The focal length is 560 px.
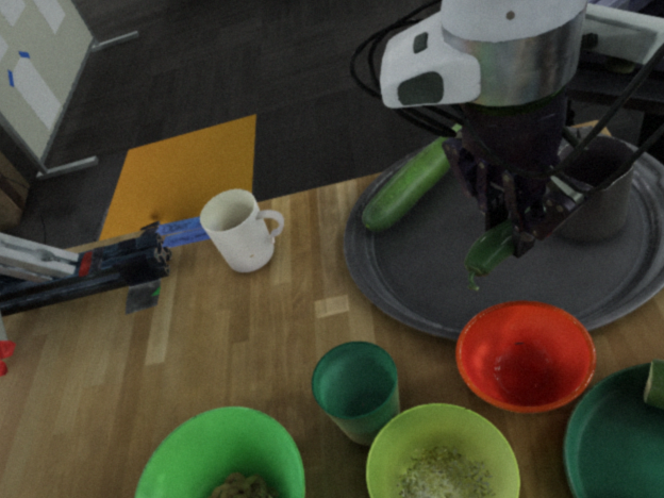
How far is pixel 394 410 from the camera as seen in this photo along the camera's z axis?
0.49 metres

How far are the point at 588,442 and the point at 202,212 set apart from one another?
476 millimetres

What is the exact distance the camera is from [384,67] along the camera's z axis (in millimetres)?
411

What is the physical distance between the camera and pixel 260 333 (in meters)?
0.64

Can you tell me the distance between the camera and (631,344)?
53.1cm

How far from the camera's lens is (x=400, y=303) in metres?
0.61

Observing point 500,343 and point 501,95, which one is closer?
point 501,95

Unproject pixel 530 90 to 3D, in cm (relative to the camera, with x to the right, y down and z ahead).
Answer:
(12.6, -10.0, 37.5)

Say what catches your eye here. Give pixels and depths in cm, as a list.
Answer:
- green cup (345, 372): 52.8 cm
- white cup (232, 248): 67.0 cm
- small green chilli pepper (488, 256): 51.2 cm
- lime-green bowl (488, 442): 47.2 cm
- red bowl (502, 378): 53.5 cm

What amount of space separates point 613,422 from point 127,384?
1.662 ft

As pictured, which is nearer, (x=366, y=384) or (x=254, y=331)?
(x=366, y=384)

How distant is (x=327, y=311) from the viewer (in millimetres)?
639

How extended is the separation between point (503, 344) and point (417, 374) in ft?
0.29

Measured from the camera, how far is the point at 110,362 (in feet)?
2.19

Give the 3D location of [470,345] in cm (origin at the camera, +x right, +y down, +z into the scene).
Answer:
(12.9, 9.1, 52.9)

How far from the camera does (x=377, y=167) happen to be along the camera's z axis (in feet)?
6.39

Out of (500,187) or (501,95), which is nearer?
(501,95)

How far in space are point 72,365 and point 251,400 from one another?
0.860 feet
